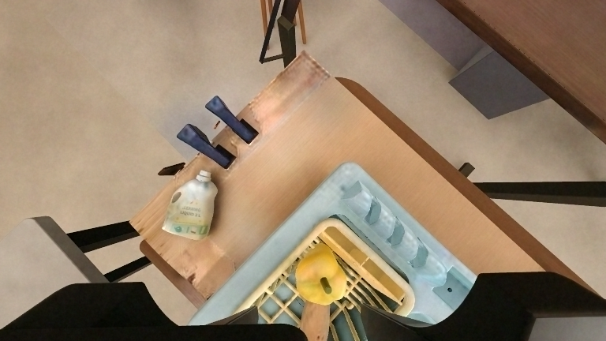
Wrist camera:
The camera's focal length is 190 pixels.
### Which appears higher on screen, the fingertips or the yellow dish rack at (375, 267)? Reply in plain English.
The yellow dish rack at (375, 267) is higher in the image.

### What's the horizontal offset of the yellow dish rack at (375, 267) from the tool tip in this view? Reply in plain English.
Probably 8.6 cm to the right.

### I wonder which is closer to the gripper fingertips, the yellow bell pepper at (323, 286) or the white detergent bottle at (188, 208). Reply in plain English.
The yellow bell pepper — that one's closer.

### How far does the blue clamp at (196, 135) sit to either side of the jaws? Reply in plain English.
Close to 14.6 cm to the left.

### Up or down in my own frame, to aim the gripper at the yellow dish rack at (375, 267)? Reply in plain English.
It's down in the gripper's frame.

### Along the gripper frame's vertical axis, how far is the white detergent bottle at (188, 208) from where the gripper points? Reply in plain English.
You'd move 1.2 cm up.

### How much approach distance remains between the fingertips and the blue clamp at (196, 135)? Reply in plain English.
The blue clamp at (196, 135) is 15.1 cm ahead.

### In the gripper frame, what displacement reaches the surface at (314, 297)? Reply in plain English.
Move the gripper 0.6 cm to the right, 3.5 cm down and 4.0 cm forward.

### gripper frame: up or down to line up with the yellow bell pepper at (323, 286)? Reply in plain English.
It's down.

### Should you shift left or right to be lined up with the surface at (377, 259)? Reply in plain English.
Right, no doubt.

